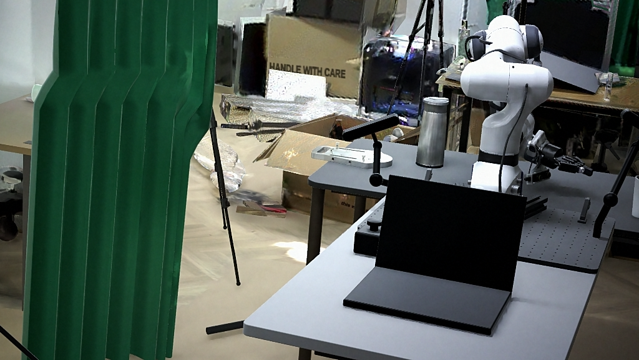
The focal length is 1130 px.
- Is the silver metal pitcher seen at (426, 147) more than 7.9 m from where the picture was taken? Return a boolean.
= false
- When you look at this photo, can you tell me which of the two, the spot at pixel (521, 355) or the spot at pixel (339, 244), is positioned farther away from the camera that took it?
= spot at pixel (339, 244)
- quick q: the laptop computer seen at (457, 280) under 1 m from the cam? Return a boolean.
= false
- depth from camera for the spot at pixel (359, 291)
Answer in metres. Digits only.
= 2.61
